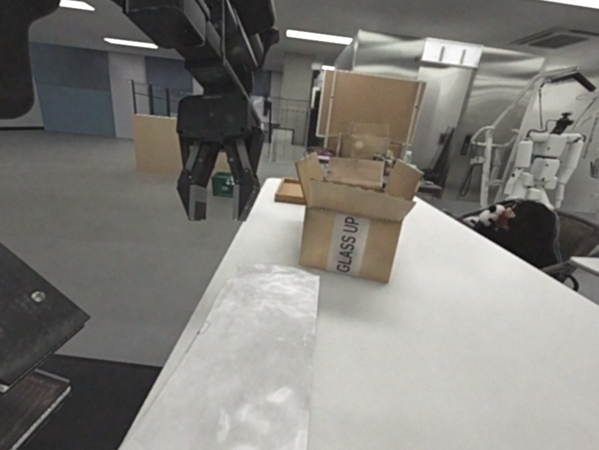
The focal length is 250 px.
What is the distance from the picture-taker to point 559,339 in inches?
12.73

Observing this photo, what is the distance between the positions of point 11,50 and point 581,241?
6.083 feet

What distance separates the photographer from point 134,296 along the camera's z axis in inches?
56.12

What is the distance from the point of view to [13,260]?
0.276 ft

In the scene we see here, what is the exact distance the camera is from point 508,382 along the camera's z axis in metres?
0.259

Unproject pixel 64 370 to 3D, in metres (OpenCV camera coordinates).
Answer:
(-0.715, 0.430, 0.794)

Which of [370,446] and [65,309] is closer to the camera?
[65,309]

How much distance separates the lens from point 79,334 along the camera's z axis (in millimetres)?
1175

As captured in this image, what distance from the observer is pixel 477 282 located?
0.423 meters

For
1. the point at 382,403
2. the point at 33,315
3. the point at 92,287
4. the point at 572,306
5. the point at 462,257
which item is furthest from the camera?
the point at 92,287

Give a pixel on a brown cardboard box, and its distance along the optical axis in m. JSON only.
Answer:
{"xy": [353, 211], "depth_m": 0.347}

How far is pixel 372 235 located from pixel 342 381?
190 millimetres

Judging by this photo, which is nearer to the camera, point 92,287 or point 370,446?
point 370,446

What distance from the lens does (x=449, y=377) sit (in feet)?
0.839

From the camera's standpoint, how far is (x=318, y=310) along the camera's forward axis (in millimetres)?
317

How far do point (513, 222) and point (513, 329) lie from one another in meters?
1.097

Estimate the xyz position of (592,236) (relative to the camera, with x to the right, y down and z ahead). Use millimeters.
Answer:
(1265, 35, 1098)

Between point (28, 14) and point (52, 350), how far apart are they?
1.636 feet
